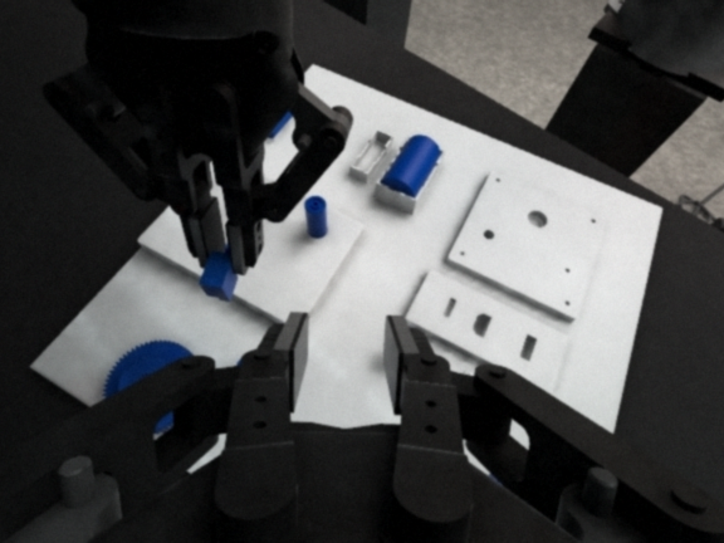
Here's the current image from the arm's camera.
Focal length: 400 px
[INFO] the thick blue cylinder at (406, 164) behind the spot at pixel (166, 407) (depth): 246 millimeters.
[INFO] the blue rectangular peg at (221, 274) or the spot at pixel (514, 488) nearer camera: The spot at pixel (514, 488).
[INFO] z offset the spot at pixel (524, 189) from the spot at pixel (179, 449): 263 millimeters.
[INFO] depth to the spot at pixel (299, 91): 160 millimeters.
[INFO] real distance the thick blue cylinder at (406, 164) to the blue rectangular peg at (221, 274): 193 millimeters.
